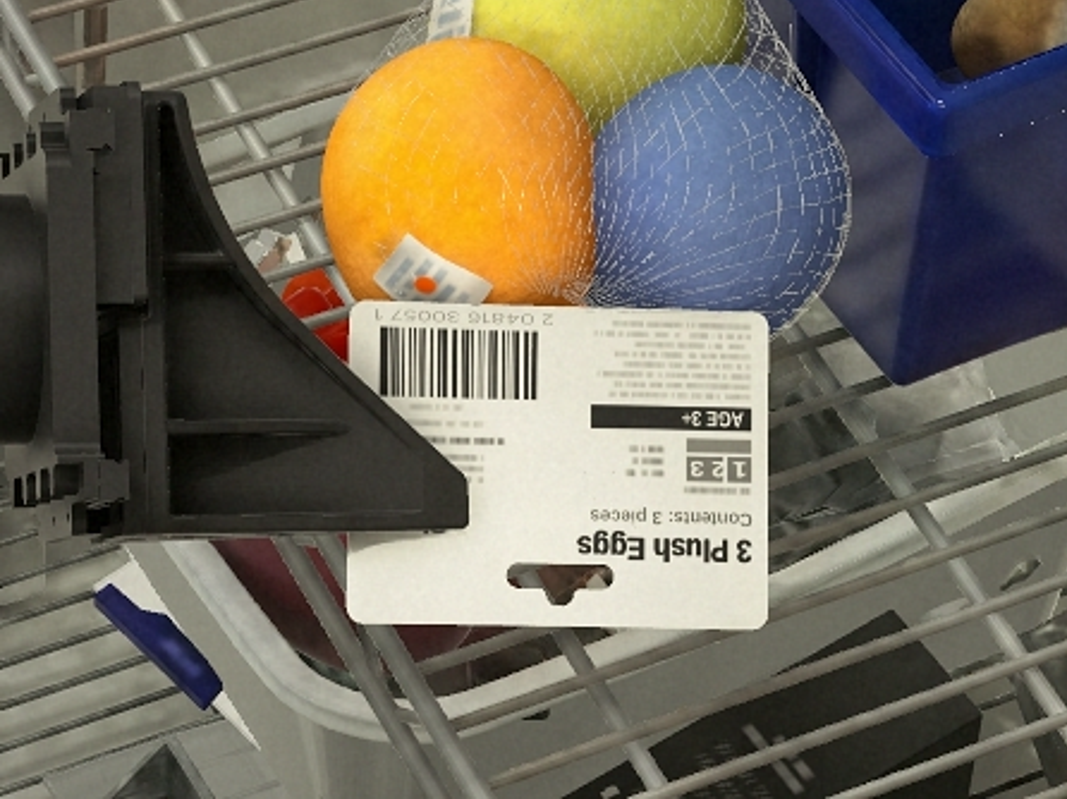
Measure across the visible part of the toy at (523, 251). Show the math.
True span: about 12.5 cm
Edges: (330, 248), (839, 256)
Span in pixels = sqrt((839 - 330)^2 + (256 - 248)^2) = 509 px
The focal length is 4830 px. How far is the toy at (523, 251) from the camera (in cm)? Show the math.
Distance = focal length * true span / span in pixels = 4830 * 12.5 / 509 = 118.6 cm
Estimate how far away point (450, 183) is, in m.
1.132
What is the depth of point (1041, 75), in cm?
119.0
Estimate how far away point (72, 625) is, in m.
2.160
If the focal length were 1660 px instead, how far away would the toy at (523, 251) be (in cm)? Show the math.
Distance = focal length * true span / span in pixels = 1660 * 12.5 / 509 = 40.8 cm
